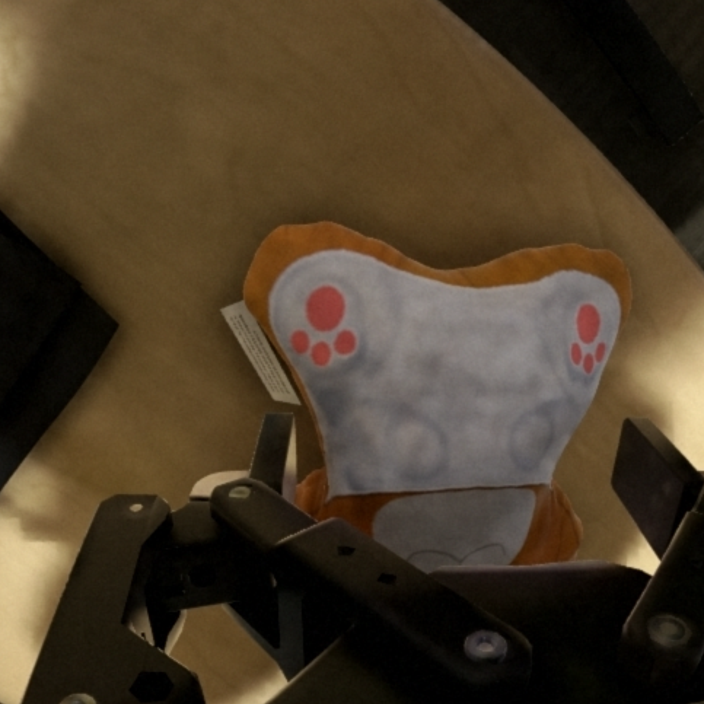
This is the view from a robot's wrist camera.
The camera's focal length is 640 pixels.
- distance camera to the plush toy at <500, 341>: 143mm.
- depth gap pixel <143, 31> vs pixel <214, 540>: 56mm.
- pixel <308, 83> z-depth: 171mm.
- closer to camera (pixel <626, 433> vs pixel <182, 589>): Pixel <182, 589>.
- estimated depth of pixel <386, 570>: 85mm.
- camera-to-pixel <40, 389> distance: 192mm.
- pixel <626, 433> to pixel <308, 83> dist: 130mm.
